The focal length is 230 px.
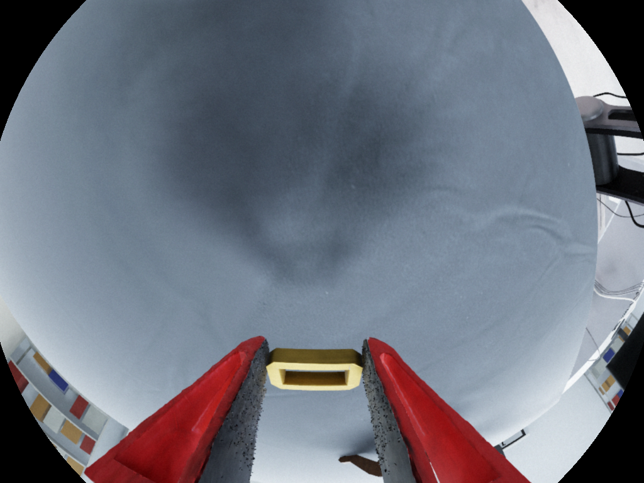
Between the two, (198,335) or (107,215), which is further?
(198,335)

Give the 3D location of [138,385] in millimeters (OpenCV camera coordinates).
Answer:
(-207, 163, 168)

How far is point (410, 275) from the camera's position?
0.11 meters

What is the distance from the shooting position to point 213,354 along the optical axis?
0.13m

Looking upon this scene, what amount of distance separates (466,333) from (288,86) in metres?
0.18

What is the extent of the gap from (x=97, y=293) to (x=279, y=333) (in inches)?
5.80

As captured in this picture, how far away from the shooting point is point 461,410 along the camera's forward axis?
19.6 centimetres

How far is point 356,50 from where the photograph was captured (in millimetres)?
69

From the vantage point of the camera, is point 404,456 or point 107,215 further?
point 107,215

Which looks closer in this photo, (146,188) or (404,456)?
(404,456)

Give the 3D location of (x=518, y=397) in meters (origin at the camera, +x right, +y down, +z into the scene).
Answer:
(0.323, 0.257, 0.221)

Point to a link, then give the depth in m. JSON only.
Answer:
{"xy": [298, 359], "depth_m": 0.063}

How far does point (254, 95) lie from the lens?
7.6 centimetres

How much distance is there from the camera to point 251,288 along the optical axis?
0.364 ft

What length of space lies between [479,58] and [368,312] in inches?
5.60

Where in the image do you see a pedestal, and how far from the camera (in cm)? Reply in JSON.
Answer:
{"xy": [370, 464], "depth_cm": 21.0}

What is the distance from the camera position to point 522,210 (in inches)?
3.80

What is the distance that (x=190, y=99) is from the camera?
0.244ft

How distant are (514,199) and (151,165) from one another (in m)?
0.18
